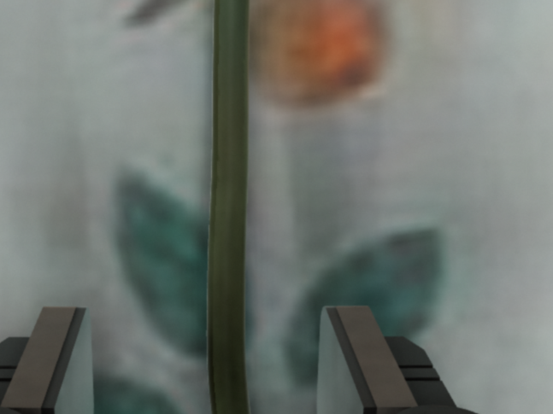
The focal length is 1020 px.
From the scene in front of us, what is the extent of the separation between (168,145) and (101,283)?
2.8 cm

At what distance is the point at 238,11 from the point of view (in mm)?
157

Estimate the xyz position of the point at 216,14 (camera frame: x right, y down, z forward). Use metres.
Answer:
(-0.009, -0.029, 0.157)

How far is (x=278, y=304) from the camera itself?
180mm

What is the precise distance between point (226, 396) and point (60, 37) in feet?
0.209

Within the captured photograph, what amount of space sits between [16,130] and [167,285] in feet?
0.122

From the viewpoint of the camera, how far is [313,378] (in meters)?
0.185

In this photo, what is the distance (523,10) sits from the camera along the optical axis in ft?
0.554

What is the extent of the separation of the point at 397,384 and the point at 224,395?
43 mm

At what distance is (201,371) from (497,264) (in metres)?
0.055

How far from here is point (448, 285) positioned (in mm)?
182

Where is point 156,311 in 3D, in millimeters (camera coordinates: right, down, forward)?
(-21, 19, 179)

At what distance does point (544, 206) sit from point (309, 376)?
0.164ft

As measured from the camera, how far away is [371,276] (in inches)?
7.09

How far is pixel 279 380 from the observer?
18.5 centimetres

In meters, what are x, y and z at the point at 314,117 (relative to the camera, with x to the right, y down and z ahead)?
(0.006, -0.015, 0.171)

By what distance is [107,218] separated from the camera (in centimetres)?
17.3

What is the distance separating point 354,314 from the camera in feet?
0.498
